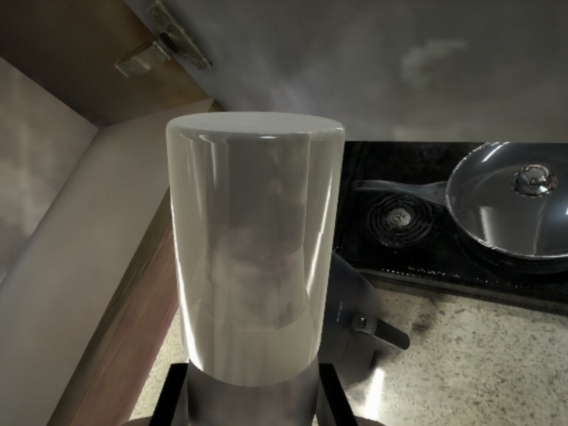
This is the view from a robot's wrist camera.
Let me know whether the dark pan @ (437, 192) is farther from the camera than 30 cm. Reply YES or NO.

YES

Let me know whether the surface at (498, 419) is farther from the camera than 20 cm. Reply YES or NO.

YES

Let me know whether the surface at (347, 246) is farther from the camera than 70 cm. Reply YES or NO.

YES

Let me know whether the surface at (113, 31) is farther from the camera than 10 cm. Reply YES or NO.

YES

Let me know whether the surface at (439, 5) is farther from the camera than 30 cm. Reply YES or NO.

NO

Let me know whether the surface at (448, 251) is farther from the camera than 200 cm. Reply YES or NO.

NO

